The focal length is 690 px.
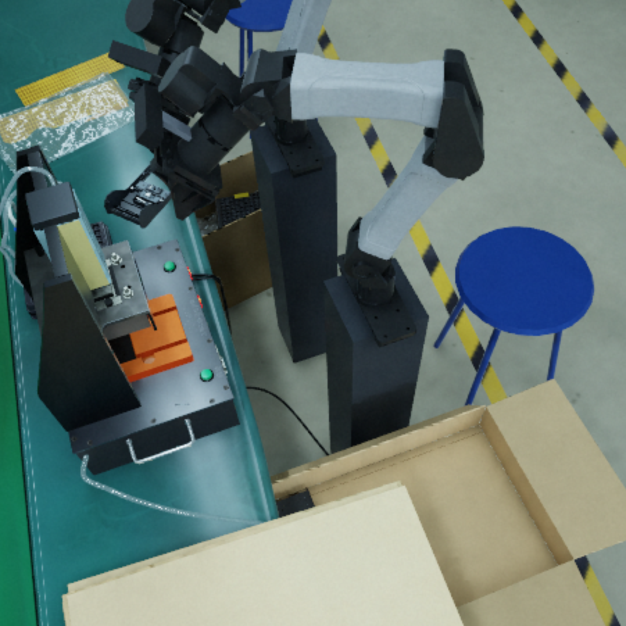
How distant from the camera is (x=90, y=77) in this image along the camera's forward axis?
5.201 feet

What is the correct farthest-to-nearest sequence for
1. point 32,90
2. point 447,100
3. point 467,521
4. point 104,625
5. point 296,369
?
point 296,369, point 32,90, point 467,521, point 104,625, point 447,100

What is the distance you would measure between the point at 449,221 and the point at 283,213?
94.7 centimetres

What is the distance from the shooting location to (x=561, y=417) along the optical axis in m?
1.256

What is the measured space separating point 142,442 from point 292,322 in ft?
2.865

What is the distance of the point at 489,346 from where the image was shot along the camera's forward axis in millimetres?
1648

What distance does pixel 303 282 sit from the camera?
1.709 meters

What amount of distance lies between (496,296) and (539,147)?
111.6 cm

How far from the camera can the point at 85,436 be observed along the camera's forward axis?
958mm

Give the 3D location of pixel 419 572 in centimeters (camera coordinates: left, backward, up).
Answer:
(-14.3, -89.7, -34.7)

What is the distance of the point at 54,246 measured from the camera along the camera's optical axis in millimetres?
769

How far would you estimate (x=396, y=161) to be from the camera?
8.060 feet

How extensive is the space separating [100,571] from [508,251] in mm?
1145

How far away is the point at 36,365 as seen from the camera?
45.37 inches

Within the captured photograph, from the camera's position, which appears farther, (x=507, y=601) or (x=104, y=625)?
(x=507, y=601)

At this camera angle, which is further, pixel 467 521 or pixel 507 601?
pixel 467 521

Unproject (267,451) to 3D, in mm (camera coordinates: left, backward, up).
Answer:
(124, -1840, -377)
